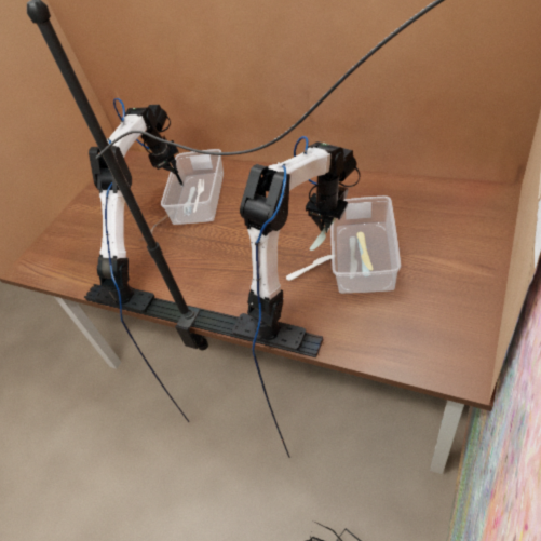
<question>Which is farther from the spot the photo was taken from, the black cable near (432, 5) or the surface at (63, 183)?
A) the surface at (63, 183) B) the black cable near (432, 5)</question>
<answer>A</answer>
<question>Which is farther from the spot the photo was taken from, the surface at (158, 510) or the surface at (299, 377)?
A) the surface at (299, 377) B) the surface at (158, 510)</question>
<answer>A</answer>
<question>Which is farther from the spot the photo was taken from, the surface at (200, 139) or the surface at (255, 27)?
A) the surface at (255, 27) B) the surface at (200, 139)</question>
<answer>B</answer>
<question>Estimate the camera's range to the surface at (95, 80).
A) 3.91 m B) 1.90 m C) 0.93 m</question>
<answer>B</answer>
